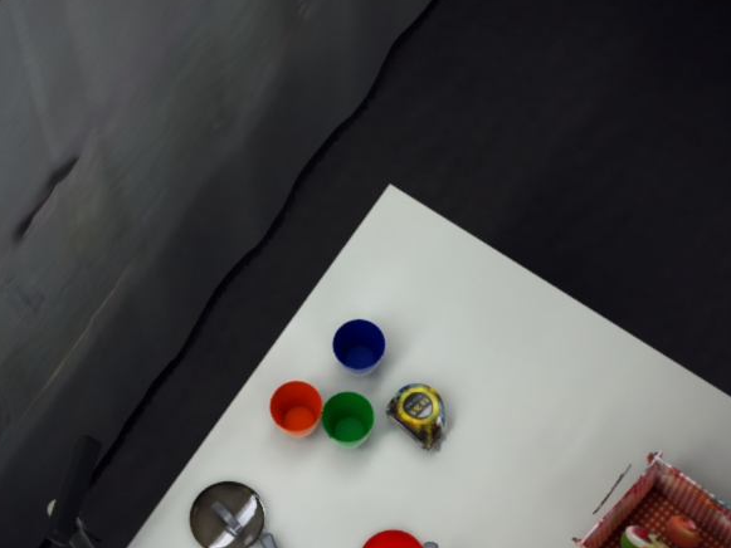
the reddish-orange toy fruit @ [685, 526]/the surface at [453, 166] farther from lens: surface at [453, 166]
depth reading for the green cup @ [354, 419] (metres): 4.2
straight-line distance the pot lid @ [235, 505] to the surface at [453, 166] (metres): 1.2
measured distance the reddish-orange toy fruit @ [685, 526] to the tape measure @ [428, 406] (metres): 0.4
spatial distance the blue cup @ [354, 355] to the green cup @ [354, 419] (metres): 0.1
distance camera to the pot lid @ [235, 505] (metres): 4.1
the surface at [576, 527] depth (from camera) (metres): 4.1
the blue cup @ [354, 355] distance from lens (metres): 4.2
